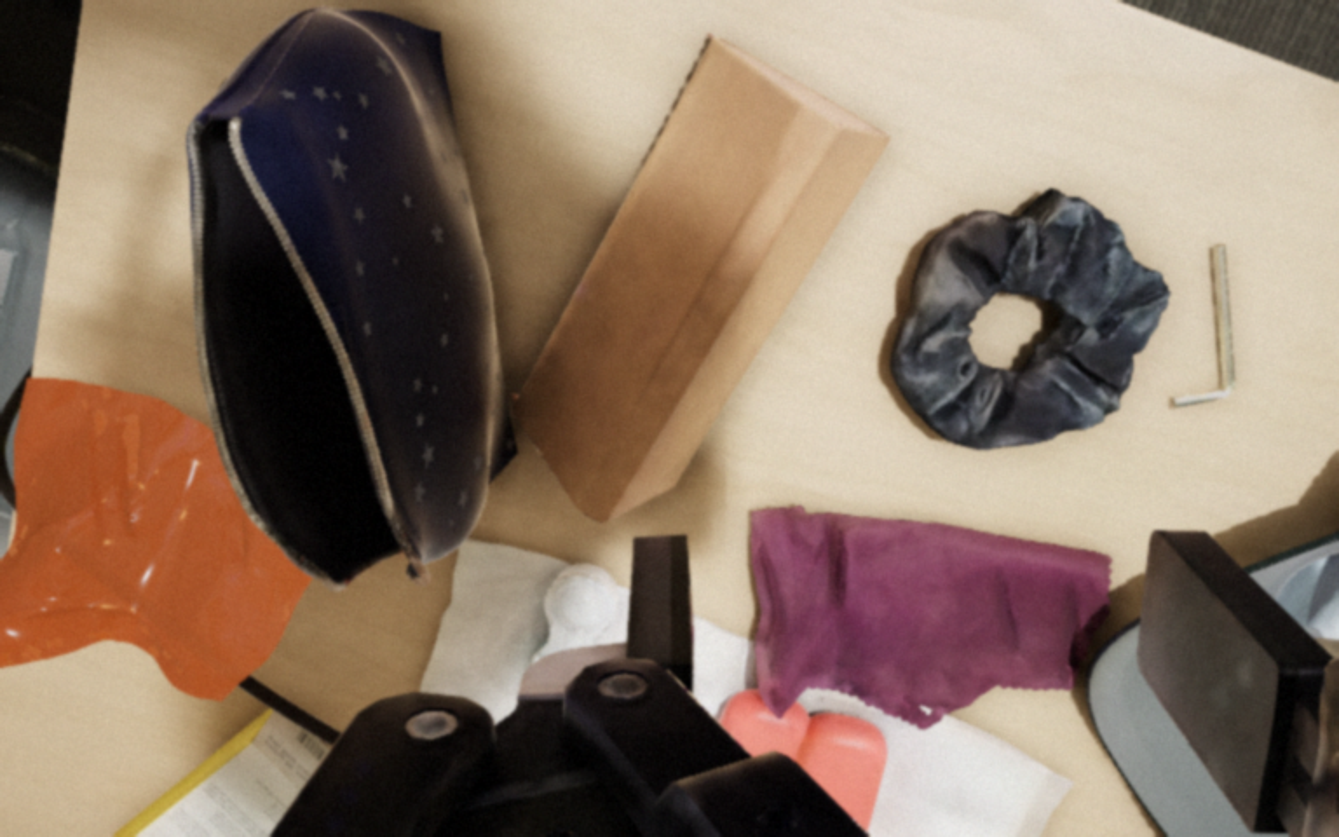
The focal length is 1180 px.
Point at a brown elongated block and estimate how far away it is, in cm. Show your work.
Location: (734, 210)
Edges: (565, 491), (801, 83)
Size in the image = √((801 − 565)² + (491 − 83)²) = 471 px
True size ≈ 16.3 cm
Depth = focal length × true size / size in the image = 1180 × 16.3 / 471 = 40.8 cm
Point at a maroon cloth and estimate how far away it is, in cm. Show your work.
Location: (842, 618)
Edges: (762, 609), (1093, 637)
Size in the image = √((1093 − 762)² + (637 − 609)²) = 332 px
True size ≈ 13.4 cm
Depth = focal length × true size / size in the image = 1180 × 13.4 / 332 = 47.6 cm
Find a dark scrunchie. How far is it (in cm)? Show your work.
Location: (956, 386)
Edges: (966, 447), (1082, 199)
Size in the image = √((1082 − 966)² + (447 − 199)²) = 274 px
True size ≈ 9.7 cm
Depth = focal length × true size / size in the image = 1180 × 9.7 / 274 = 41.8 cm
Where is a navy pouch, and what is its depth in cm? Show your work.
Location: (299, 295)
Edges: (295, 12), (382, 561)
Size in the image = √((382 − 295)² + (561 − 12)²) = 556 px
True size ≈ 19.4 cm
Depth = focal length × true size / size in the image = 1180 × 19.4 / 556 = 41.2 cm
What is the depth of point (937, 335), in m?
0.424
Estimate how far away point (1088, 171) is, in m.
0.421
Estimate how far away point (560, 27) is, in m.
0.424
